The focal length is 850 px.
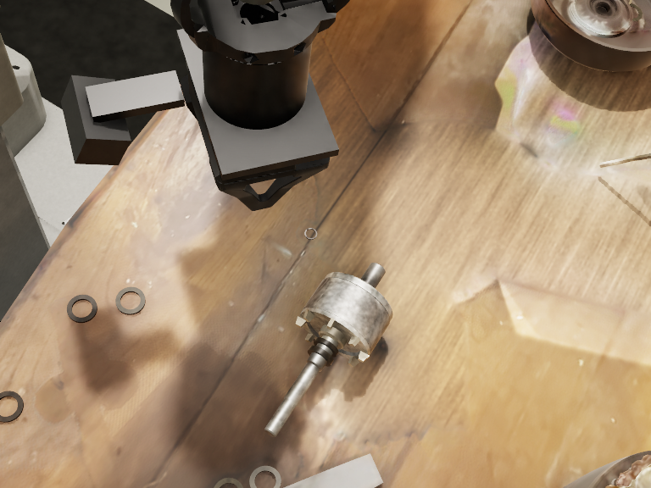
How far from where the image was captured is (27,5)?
5.282 feet

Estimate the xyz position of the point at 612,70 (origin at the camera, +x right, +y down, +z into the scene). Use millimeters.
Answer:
(231, -139, 684)

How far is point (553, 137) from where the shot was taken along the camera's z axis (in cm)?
67.8

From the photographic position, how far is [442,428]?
563mm

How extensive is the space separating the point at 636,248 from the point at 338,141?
23.9 centimetres

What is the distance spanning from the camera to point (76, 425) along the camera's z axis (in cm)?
53.8

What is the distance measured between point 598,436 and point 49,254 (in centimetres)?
39.4

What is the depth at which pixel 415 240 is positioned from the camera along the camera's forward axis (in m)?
0.623

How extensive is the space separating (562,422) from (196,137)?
333 mm

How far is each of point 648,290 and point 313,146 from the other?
308 millimetres

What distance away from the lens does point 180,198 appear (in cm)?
61.7

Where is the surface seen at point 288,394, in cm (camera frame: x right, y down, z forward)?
(-2.3, 9.4, 53.1)

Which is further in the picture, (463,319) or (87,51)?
(87,51)

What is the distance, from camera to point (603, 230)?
2.116ft

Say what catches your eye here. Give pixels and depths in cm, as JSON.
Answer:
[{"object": "silver motor rotor", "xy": [340, 317], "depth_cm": 53.3}, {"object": "dark grey washer", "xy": [91, 316], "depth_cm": 56.8}]

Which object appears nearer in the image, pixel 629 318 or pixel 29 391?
pixel 29 391

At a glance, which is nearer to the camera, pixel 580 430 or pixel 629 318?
pixel 580 430

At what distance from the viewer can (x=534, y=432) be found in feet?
1.867
